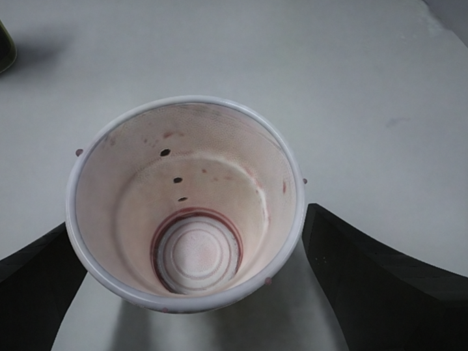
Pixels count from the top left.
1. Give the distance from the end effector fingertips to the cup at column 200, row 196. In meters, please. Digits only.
0.025
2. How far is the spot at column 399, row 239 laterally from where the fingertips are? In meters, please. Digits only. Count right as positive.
+0.124
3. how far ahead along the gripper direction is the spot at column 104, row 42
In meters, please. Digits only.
0.198
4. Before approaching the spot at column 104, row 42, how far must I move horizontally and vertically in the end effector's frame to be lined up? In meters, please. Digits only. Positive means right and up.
[-0.095, +0.082]
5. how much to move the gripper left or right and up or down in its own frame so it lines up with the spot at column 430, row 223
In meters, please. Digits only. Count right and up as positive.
[+0.149, -0.029]
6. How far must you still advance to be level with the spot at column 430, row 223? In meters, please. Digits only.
0.035
